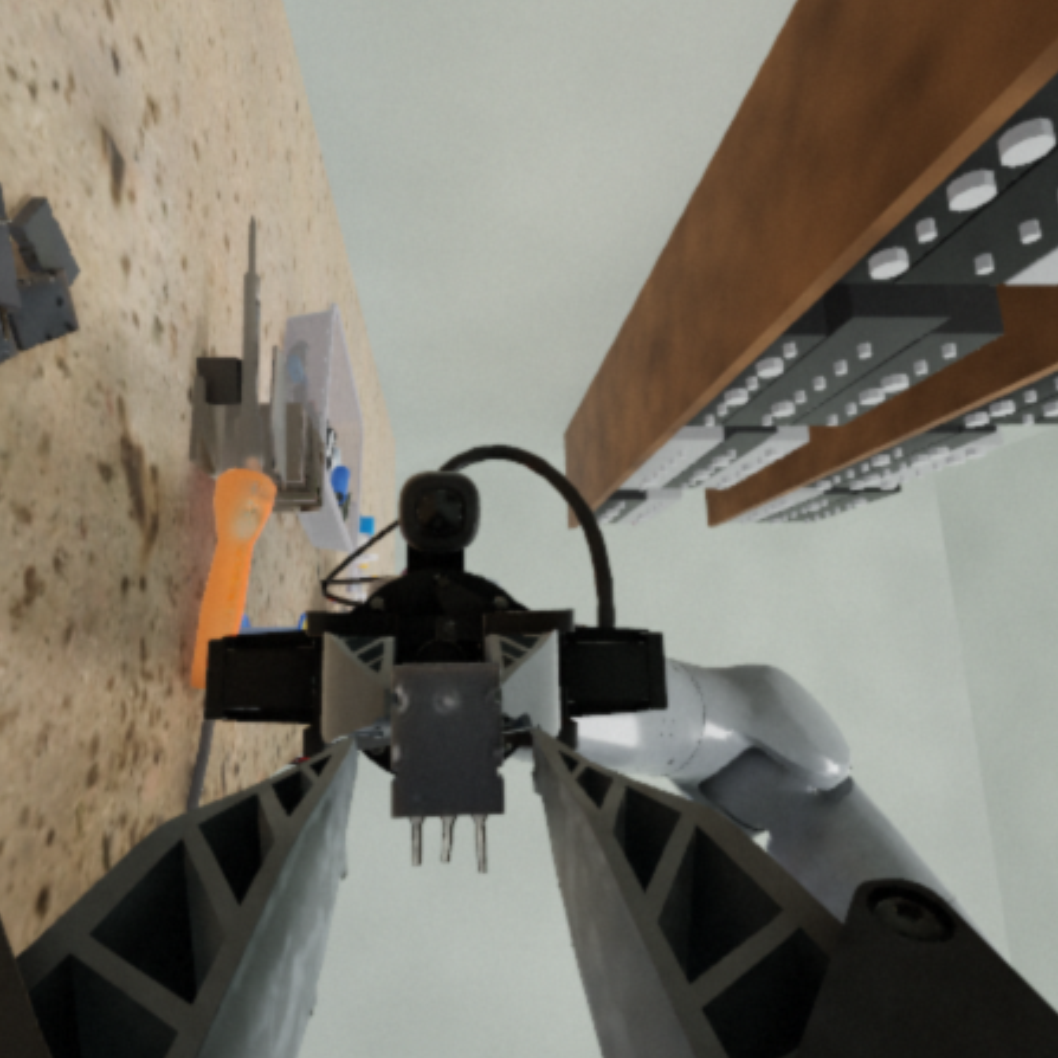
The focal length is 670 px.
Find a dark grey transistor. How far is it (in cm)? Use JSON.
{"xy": [429, 770], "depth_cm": 11.6}
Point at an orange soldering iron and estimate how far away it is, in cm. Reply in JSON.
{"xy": [240, 519], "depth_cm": 34.2}
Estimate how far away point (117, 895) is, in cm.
6.4
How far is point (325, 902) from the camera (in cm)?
8.6
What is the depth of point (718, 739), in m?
0.462
